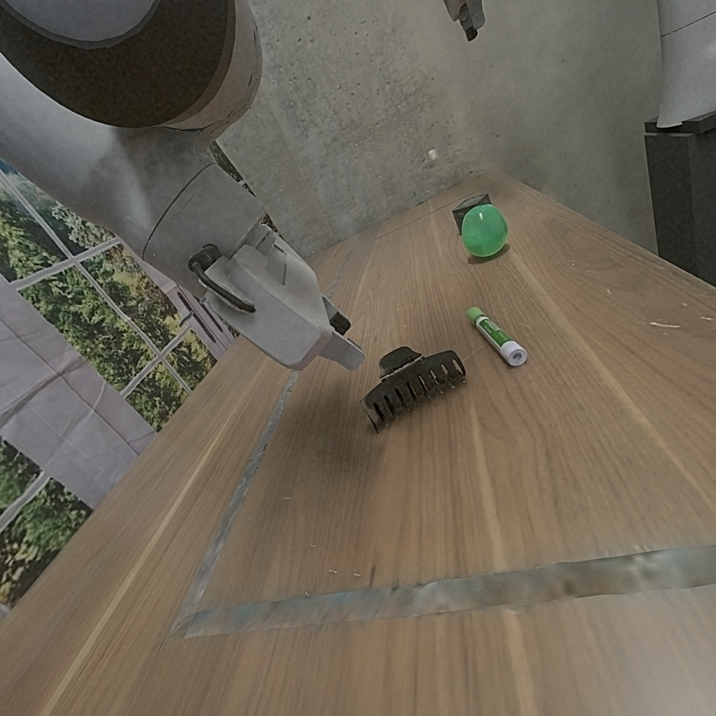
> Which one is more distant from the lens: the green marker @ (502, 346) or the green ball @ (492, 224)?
green ball
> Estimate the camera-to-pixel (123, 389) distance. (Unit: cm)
60.7
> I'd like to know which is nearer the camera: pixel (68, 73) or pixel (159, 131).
pixel (68, 73)
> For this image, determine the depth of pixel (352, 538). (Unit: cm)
27.9
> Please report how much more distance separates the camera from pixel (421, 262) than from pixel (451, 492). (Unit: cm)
47.4
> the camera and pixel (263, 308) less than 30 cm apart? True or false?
true
